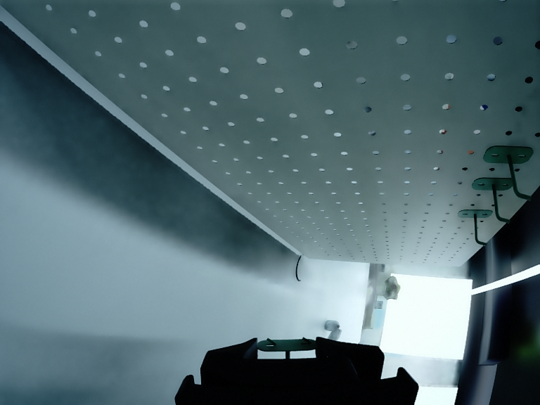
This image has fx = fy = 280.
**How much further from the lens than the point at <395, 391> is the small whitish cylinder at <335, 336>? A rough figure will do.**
Approximately 77cm.

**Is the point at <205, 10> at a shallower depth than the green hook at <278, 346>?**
Yes.

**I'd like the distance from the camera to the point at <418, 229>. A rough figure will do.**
It's roughly 35cm from the lens.

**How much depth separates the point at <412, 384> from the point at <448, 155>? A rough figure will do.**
It's 10cm deeper.

